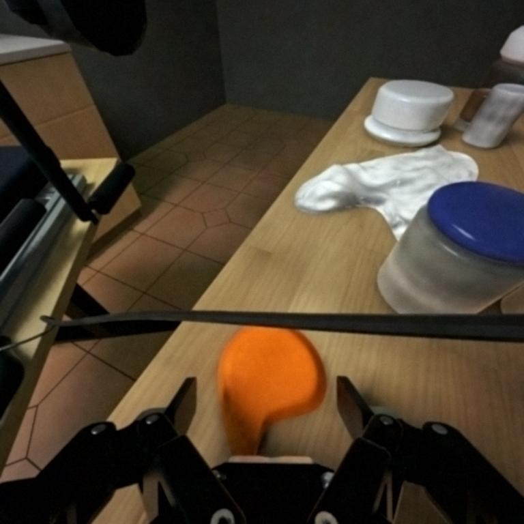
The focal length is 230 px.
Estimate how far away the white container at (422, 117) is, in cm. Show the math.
Real span ≈ 12.2 cm
Opposite edges: (375, 98), (440, 125)
Apparent span = sqrt((440 - 375)^2 + (125 - 98)^2) = 70 px
Depth = focal length * real span / apparent span = 230 * 12.2 / 70 = 40.1 cm
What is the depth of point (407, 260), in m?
0.179
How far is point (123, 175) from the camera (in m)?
0.599
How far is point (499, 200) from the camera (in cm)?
15.4
